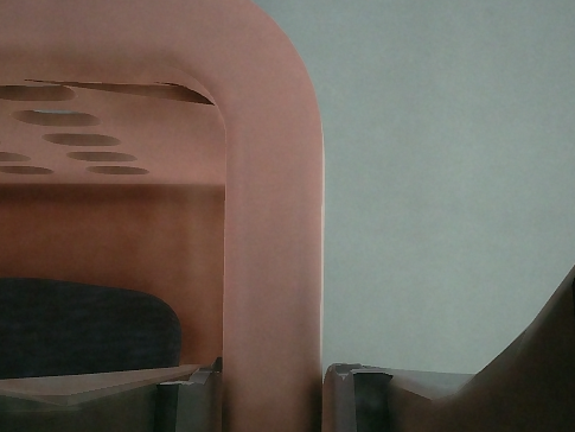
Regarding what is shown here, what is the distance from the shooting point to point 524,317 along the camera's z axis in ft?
0.69

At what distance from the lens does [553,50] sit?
8.71 inches

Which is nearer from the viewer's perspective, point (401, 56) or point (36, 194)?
point (36, 194)

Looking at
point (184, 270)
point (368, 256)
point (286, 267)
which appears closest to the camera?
point (286, 267)

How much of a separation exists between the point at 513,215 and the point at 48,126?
0.14 meters

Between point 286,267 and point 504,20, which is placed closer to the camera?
point 286,267

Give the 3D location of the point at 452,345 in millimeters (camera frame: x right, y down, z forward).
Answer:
(40, 32, 209)

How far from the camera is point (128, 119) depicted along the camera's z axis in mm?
105

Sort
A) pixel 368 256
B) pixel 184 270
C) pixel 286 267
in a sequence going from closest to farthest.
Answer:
pixel 286 267
pixel 184 270
pixel 368 256

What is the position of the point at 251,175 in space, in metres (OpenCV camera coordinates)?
(-0.003, -0.004, 0.076)

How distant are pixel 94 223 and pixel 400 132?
86 mm

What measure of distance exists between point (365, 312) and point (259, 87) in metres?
0.14

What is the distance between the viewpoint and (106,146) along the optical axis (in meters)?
0.12

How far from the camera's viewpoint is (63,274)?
17.0 centimetres

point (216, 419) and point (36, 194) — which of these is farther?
point (36, 194)

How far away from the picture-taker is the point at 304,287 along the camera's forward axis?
7.6 centimetres

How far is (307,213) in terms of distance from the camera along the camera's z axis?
0.249ft

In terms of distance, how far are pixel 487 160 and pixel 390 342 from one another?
5.2cm

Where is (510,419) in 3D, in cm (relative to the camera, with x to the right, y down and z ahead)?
(0.6, 0.5, 2.2)

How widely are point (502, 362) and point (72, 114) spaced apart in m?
0.10

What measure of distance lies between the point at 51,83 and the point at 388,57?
0.482 ft

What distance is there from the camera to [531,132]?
0.714 ft

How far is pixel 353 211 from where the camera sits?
0.707ft
